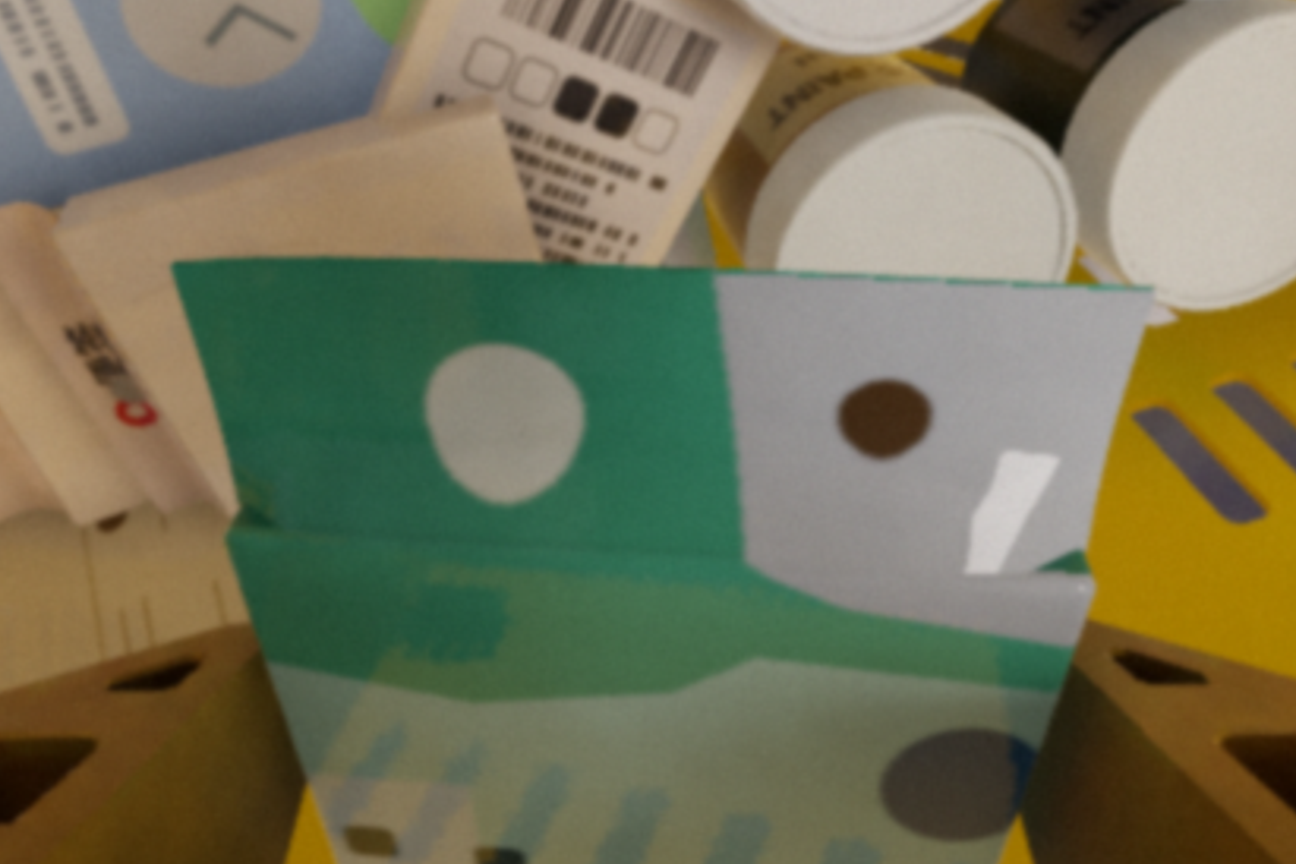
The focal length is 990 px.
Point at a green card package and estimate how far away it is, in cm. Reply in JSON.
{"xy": [843, 676], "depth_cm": 7.4}
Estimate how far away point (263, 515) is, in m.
0.072
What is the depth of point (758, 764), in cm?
8.0
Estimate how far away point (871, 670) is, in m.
0.073
